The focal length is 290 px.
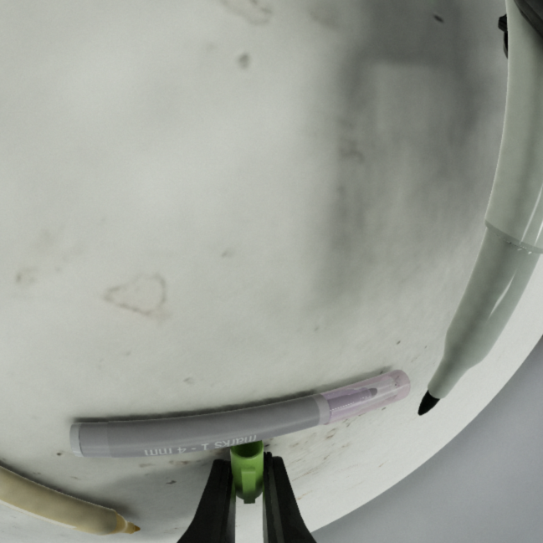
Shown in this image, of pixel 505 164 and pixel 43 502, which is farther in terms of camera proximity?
pixel 43 502

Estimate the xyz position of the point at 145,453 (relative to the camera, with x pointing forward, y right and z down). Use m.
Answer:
(0.061, -0.034, 0.050)

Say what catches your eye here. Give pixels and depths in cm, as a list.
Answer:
- white pen (517, 217): 2.5 cm
- highlighter pen (31, 502): 5.5 cm
- pale purple pen cap (389, 391): 9.6 cm
- grey pen (100, 439): 5.7 cm

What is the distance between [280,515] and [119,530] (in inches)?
3.77

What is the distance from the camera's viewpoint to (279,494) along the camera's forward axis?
75 millimetres

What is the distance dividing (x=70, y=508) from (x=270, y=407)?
103mm

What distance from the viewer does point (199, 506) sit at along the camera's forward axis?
6.9 centimetres

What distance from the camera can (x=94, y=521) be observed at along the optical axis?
75 mm

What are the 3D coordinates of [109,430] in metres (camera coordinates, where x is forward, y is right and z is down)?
(0.060, -0.043, 0.043)

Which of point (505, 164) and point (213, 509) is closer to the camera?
point (505, 164)

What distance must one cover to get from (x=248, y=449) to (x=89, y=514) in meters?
0.087

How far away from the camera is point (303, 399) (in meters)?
0.087

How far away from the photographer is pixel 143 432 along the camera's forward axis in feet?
0.206

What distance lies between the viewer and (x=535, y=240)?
24 mm

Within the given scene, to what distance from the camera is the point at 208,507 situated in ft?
0.226

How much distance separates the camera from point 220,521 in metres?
0.064

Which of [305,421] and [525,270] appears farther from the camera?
[305,421]
